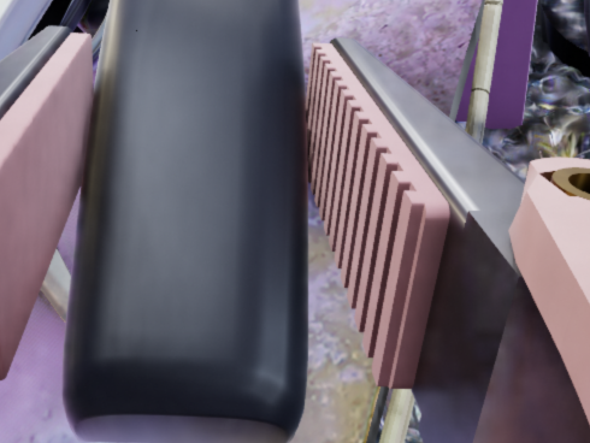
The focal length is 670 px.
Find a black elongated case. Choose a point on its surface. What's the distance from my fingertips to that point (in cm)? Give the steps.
Where the fingertips would meet: at (200, 97), depth ≈ 10.7 cm
Black elongated case: at (183, 82), depth ≈ 10.0 cm
Ahead = object depth − fingertip depth = 10.0 − 10.7 = -0.7 cm
Right of the fingertips ≈ -0.2 cm
Down from the fingertips ≈ -0.1 cm
Straight-line distance = √(ahead² + right² + down²) = √((-0.7)² + (-0.2)² + (-0.1)²) = 0.7 cm
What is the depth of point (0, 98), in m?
0.070
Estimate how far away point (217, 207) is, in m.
0.087
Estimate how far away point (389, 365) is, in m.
0.061
